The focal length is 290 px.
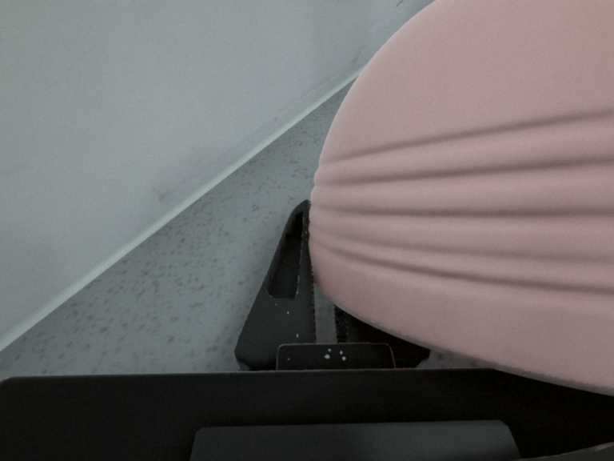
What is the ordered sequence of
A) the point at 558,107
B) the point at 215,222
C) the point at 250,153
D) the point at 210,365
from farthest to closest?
the point at 250,153
the point at 215,222
the point at 210,365
the point at 558,107

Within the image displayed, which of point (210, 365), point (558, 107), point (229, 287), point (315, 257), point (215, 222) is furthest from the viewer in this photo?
point (215, 222)

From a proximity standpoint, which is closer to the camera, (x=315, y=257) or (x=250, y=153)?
(x=315, y=257)

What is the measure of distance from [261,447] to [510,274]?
0.042 metres

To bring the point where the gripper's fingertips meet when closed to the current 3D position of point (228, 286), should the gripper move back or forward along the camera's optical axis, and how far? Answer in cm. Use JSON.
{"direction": "forward", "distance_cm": 3.4}

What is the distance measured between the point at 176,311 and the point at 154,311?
0.012 m

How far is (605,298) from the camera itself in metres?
0.038

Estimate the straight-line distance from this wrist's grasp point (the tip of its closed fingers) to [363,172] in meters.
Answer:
0.063

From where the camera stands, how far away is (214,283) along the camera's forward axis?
160 millimetres

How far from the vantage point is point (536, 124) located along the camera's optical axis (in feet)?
0.137

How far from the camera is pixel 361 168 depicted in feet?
0.206

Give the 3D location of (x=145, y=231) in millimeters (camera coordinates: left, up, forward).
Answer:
(106, -1, 192)

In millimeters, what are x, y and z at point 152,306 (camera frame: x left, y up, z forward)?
(82, -40, 155)

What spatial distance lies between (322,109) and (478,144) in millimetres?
267

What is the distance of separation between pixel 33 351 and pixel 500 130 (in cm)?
20.7

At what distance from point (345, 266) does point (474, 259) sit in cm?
2.8

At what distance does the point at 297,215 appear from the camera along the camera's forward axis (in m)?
0.110

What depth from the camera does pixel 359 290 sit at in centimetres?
6.3

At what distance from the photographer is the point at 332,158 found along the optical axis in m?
0.078

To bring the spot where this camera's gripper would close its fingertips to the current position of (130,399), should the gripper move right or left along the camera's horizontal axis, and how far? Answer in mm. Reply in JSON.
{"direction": "left", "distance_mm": 35}

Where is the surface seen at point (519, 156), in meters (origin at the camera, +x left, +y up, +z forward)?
(-0.031, 0.011, 0.042)

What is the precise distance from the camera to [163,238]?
0.188 metres

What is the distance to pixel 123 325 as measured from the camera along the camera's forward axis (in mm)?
149

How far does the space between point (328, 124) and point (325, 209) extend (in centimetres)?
21.2

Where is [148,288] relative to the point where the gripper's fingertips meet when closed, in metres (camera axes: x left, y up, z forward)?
(0.094, -0.041, 0.038)

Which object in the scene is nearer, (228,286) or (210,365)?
(210,365)

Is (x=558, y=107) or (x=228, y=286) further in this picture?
(x=228, y=286)
